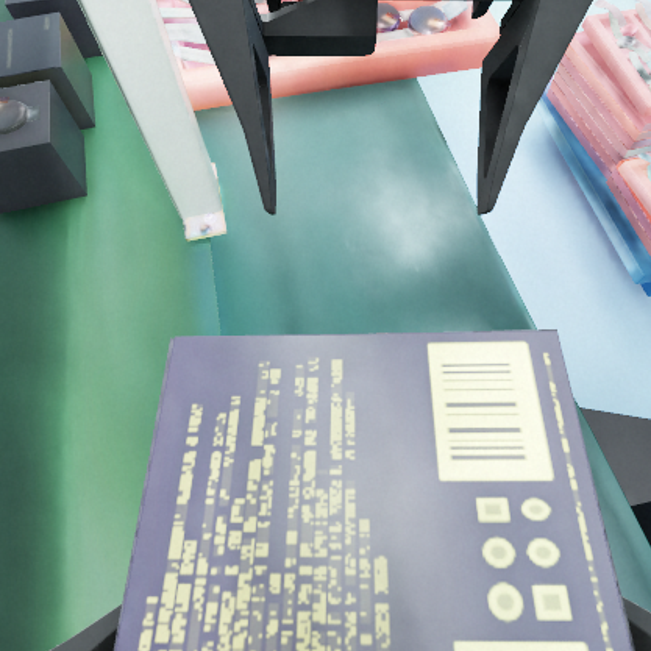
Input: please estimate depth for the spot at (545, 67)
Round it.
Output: 18 centimetres.
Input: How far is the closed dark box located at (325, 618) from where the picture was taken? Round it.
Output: Close to 7 centimetres.
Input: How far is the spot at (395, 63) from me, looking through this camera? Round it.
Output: Roughly 53 centimetres from the viewpoint.
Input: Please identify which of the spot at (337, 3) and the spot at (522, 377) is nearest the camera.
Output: Closer: the spot at (522, 377)
